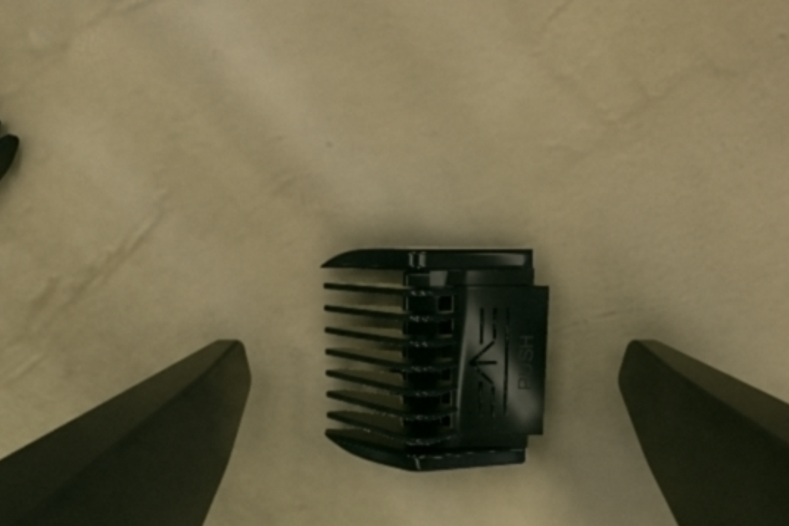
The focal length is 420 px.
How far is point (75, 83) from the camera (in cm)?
9.0
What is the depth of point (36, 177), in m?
0.092
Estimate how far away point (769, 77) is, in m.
0.089
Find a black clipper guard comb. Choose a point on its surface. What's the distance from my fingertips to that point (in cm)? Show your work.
Where the fingertips would meet: pixel (434, 363), depth ≈ 7.7 cm
Black clipper guard comb: pixel (490, 376), depth ≈ 8.6 cm
Forward = object depth − fingertip depth = 8.6 − 7.7 = 0.9 cm
Right of the fingertips ≈ 1.2 cm
Down from the fingertips ≈ 0.4 cm
Straight-line distance = √(forward² + right² + down²) = √(0.9² + 1.2² + 0.4²) = 1.6 cm
